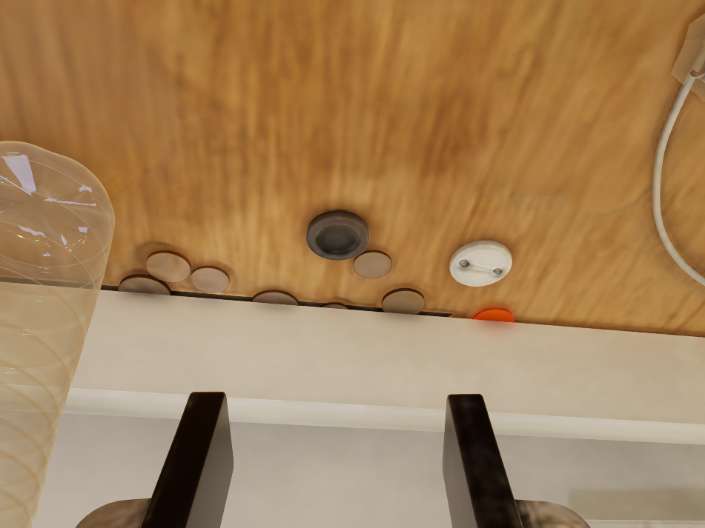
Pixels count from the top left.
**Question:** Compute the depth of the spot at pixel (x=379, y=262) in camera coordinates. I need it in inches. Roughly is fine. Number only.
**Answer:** 11

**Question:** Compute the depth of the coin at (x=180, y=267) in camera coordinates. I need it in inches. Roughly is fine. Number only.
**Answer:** 11

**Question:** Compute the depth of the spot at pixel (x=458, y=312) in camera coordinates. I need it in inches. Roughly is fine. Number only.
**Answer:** 13

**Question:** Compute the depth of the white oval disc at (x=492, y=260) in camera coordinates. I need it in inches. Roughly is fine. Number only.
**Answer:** 11

